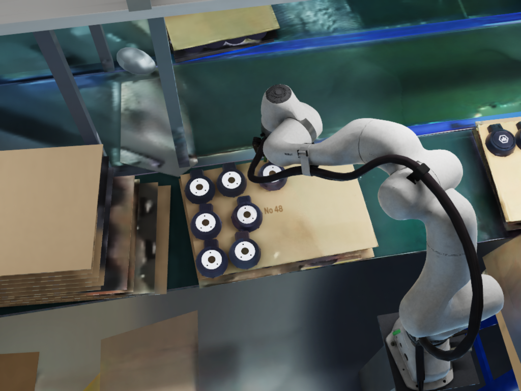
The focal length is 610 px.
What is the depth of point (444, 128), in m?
2.102
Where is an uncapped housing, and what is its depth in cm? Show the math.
Location: (243, 238)
Opposite edges: (230, 261), (255, 241)
Size in pixels = sqrt((255 - 230)**2 + (261 - 241)**2) = 32 px
True size ~ 9.2 cm
Depth = focal length * true size / size in pixels = 610 * 9.2 / 32 = 175.4 cm
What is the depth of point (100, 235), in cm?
165.1
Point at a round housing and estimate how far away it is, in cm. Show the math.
Location: (192, 191)
Opposite edges: (190, 178), (209, 201)
Size in pixels = sqrt((209 - 190)**2 + (201 - 178)**2) = 30 px
True size ~ 9.1 cm
Depth = focal length * true size / size in pixels = 610 * 9.1 / 30 = 185.0 cm
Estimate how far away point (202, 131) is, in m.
2.081
